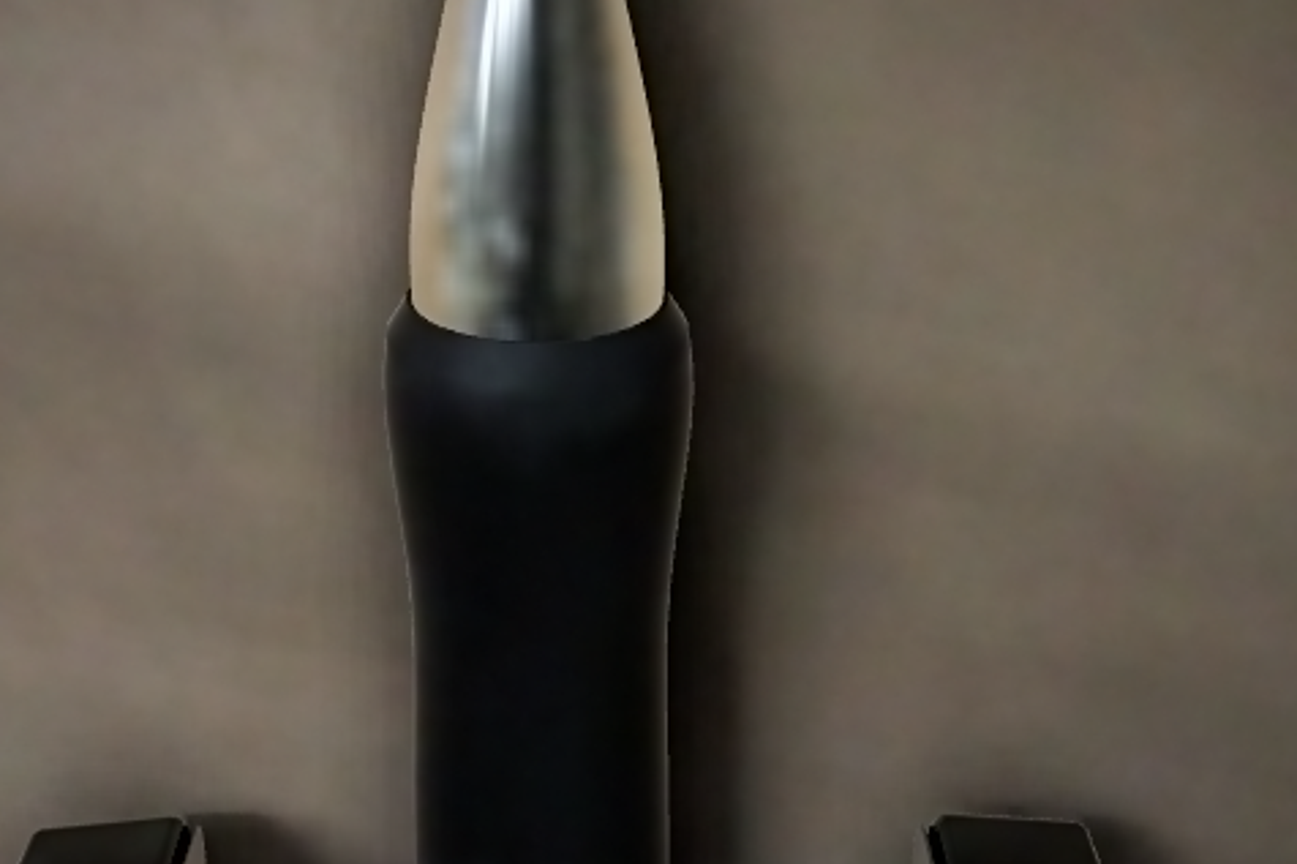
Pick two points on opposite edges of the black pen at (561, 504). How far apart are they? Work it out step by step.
Actual size ≈ 1.1 cm
Endpoints: (397, 504), (680, 504)
Apparent size = 680 − 397 = 283 px
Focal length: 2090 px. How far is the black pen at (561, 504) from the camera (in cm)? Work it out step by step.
Distance = focal length × actual size ÷ apparent size = 2090 × 1.1 ÷ 283 = 8.1 cm
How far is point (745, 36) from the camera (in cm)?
7.9
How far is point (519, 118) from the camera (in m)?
0.071
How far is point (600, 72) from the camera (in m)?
0.071
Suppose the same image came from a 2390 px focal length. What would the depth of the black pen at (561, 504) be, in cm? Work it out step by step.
Distance = focal length × actual size ÷ apparent size = 2390 × 1.1 ÷ 283 = 9.3 cm
